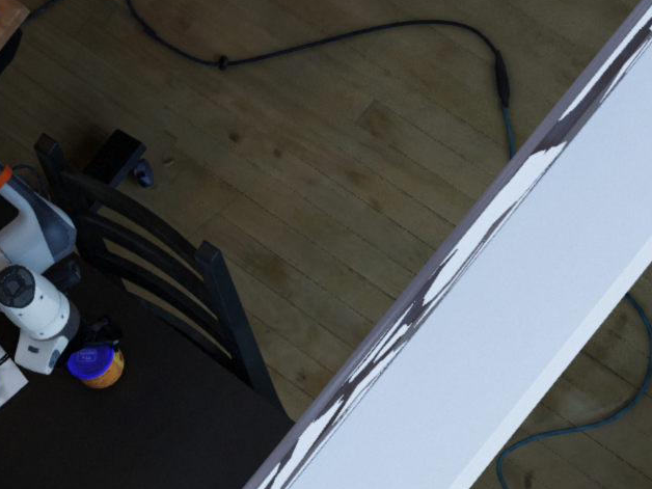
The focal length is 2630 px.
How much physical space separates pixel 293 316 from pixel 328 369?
141mm

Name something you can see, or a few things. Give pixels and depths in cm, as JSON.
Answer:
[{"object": "black chair", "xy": [54, 166], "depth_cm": 438.2}, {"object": "cable", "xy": [500, 80], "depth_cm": 531.1}, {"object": "white rectangular sheet", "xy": [7, 382], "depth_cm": 454.4}]

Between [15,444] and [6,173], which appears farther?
[15,444]

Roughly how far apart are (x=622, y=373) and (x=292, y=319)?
68.6 centimetres

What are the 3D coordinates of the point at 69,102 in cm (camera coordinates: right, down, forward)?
(-54.8, -30.3, 561.6)

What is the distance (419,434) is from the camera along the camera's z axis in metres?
2.882

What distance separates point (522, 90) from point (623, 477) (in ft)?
2.788

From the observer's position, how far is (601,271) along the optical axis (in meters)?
2.894

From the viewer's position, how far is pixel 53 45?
18.645ft

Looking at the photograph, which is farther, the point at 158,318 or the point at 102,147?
the point at 102,147

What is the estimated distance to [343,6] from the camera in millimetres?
5512

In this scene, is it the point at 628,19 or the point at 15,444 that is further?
the point at 15,444

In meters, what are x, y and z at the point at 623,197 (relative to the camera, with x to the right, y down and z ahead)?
(0.330, -0.052, 2.920)

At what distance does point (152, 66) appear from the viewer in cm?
559.0

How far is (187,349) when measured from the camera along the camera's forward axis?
14.661 ft

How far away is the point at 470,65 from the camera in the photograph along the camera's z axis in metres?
5.371

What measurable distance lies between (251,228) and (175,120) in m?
0.317

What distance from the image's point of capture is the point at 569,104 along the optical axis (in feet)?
9.566
